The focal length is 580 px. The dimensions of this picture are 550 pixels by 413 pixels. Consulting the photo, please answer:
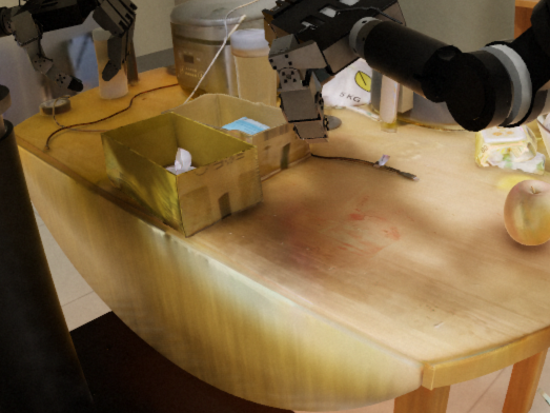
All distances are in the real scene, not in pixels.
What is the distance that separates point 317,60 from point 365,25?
5.8cm

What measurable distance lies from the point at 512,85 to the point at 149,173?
496 mm

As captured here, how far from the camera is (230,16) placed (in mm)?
1095

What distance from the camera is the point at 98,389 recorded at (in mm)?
973

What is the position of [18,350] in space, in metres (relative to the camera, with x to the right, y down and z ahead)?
(-0.310, 0.181, 0.648)

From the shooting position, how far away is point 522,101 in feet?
1.345

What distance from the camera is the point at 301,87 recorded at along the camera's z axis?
57.1 cm

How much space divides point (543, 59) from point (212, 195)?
1.523ft

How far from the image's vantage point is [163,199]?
75.2cm

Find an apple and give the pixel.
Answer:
(535, 215)

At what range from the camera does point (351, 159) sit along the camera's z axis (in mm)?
902

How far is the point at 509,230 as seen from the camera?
0.659 meters

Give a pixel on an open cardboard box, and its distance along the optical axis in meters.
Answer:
(137,154), 0.771 meters

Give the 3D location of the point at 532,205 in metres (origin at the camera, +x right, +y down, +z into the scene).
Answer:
(0.297, 0.004, 0.627)

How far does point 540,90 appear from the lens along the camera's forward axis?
15.98 inches
